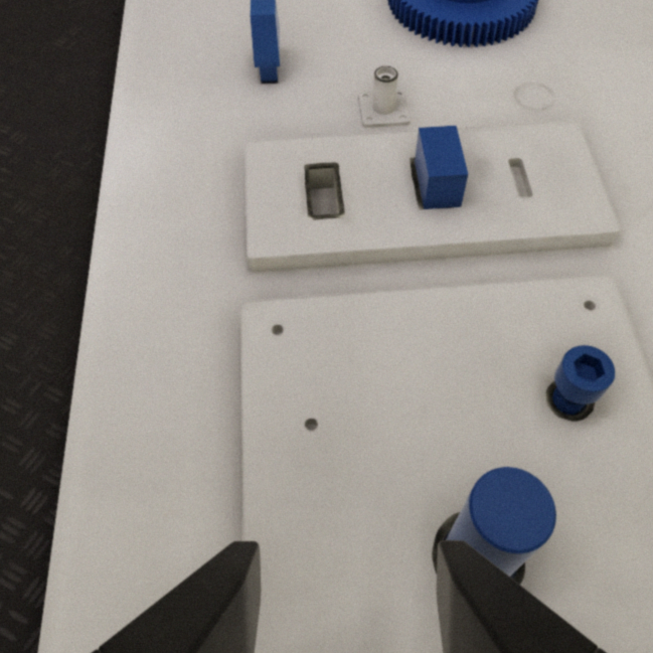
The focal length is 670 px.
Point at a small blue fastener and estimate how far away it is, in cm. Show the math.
Location: (577, 374)
Opposite edges: (561, 360), (599, 398)
Apparent span = sqrt((599 - 561)^2 + (398 - 360)^2) = 54 px
Real span: about 1.3 cm
Distance = focal length * real span / apparent span = 670 * 1.3 / 54 = 16.1 cm
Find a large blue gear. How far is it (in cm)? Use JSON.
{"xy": [495, 5], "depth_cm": 26.8}
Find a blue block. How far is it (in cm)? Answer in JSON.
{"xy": [268, 59], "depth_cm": 24.7}
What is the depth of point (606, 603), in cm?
15.3
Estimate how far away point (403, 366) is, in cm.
18.4
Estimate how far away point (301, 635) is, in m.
0.149
